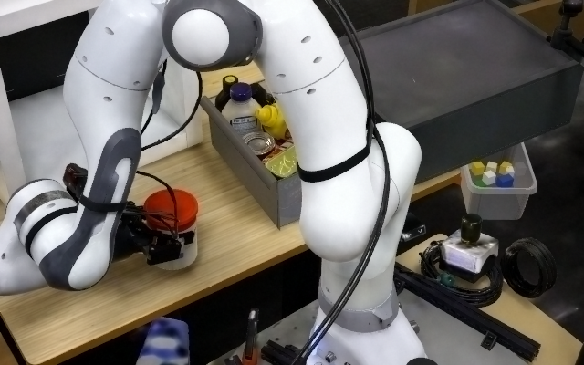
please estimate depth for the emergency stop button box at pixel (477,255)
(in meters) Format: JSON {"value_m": 1.55}
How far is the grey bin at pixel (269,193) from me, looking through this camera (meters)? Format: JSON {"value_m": 1.63}
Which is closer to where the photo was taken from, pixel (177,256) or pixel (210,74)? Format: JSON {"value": "pixel (177,256)"}
